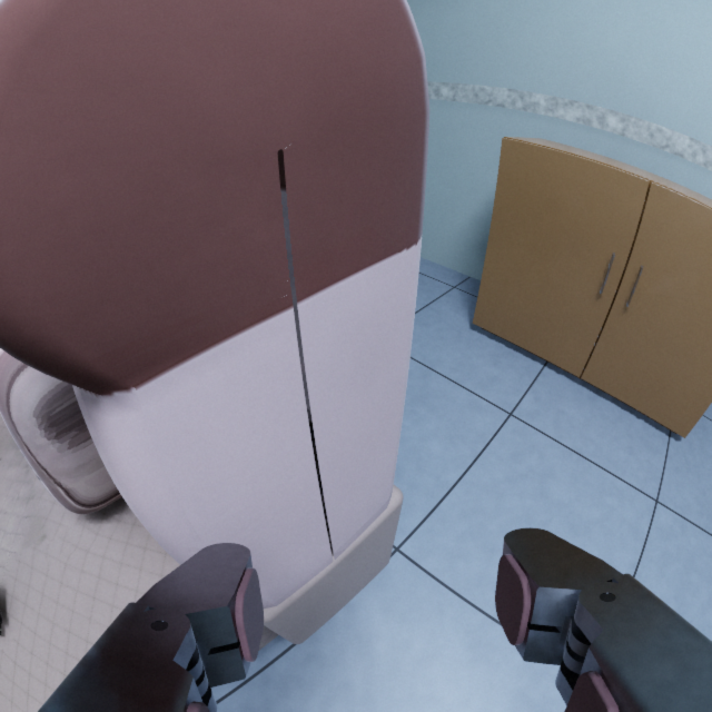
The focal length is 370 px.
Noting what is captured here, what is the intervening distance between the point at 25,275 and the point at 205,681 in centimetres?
14.6

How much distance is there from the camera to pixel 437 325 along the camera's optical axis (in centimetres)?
153.6

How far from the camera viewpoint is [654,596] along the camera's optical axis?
0.061 meters

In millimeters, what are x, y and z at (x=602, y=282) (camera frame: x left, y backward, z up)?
(-796, -988, 239)

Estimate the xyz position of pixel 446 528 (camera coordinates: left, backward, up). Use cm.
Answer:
(-23.1, -84.9, -44.1)

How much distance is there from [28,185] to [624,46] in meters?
1.730

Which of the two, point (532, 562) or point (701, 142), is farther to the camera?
point (701, 142)

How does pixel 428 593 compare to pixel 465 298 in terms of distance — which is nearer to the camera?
pixel 428 593

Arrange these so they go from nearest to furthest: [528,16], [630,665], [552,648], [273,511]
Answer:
[630,665]
[552,648]
[273,511]
[528,16]

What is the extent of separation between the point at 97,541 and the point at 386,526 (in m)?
0.476

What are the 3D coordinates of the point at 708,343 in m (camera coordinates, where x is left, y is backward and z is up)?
(-1.100, -0.774, 0.040)

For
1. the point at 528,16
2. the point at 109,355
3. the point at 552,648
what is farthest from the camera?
the point at 528,16

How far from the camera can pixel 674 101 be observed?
29.69 inches

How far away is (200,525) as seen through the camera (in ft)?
0.752

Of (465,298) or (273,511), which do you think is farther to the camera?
(465,298)

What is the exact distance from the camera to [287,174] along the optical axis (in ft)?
0.522

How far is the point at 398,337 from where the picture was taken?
316 mm

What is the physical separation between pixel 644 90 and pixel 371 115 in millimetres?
1527

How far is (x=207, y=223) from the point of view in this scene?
0.143 metres

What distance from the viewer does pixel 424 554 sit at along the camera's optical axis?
79.8 centimetres

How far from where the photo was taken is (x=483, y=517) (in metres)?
0.866

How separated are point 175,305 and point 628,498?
1.237 meters

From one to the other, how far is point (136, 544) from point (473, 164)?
6.126 ft
